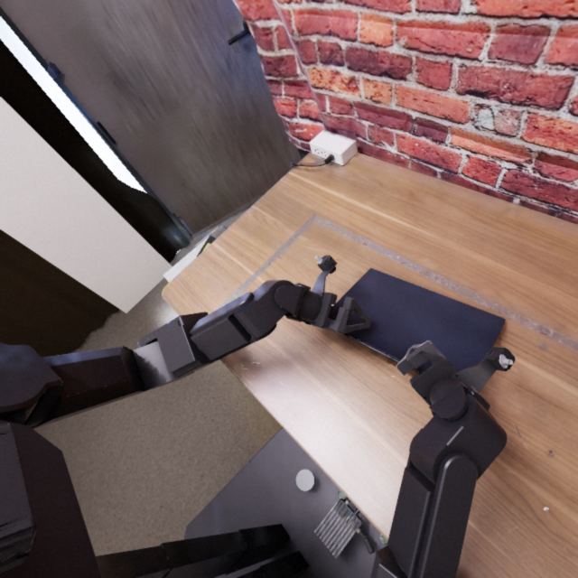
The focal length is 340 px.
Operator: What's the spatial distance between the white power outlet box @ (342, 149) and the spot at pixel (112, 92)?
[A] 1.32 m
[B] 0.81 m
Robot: A
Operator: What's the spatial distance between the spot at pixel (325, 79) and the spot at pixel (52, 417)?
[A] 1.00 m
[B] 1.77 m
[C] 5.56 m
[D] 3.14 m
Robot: A
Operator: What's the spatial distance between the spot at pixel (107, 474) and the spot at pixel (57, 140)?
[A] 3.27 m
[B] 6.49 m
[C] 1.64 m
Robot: C
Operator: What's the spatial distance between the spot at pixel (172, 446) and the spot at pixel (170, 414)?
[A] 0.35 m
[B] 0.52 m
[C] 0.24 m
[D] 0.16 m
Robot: D
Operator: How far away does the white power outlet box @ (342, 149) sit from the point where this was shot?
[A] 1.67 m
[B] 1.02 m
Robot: B
